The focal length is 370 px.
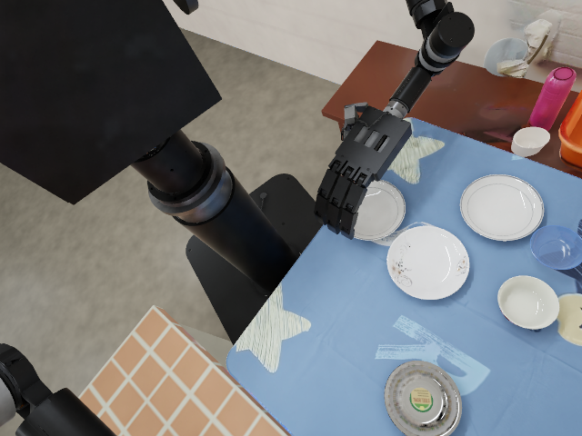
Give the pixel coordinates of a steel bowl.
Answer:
(432, 409)

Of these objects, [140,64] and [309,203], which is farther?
[309,203]

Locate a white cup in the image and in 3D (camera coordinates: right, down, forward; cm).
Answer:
(539,138), at (72.6, -23.2, 109.4)

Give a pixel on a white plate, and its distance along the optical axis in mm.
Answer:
(418, 268), 860 mm

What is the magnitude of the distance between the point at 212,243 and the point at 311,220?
549 mm

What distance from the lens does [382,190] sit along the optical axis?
96.5 cm

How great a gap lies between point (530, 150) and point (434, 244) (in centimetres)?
47.4

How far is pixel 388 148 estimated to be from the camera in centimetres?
76.3

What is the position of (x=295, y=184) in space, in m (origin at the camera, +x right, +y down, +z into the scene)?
(0.016, -0.131, 1.480)

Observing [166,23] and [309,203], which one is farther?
[309,203]

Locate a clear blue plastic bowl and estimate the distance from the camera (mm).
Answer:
(558,245), 802 mm

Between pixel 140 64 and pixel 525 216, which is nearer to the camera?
pixel 140 64

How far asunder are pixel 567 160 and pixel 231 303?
112.5cm

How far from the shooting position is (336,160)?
80.1cm

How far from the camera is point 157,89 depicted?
0.537 metres

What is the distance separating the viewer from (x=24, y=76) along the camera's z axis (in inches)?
17.23

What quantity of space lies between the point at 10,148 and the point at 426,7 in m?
0.753

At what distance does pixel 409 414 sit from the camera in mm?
747

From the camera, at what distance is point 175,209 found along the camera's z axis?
764 millimetres

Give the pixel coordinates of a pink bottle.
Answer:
[543, 114]

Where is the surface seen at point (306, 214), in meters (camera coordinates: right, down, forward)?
(0.056, -0.012, 1.408)

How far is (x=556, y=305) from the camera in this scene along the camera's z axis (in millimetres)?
716
